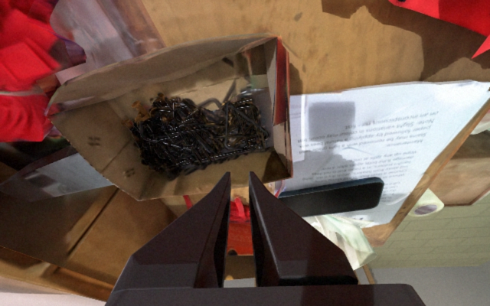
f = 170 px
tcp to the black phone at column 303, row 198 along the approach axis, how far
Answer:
The forward distance from the fingertips along the gripper's pointing direction to the black phone is 10.9 centimetres.
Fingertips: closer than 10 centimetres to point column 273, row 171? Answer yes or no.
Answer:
Yes.
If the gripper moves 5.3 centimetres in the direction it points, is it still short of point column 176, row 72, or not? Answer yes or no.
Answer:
Yes.
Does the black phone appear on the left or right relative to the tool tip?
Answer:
The side of the gripper that the black phone is on is the right.
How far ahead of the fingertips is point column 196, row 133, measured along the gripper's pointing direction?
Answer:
Moving straight along its axis, the tool tip reaches the level of point column 196, row 133 after 9.8 centimetres.
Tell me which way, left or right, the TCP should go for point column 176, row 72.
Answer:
To center on point column 176, row 72, the arm must translate left.
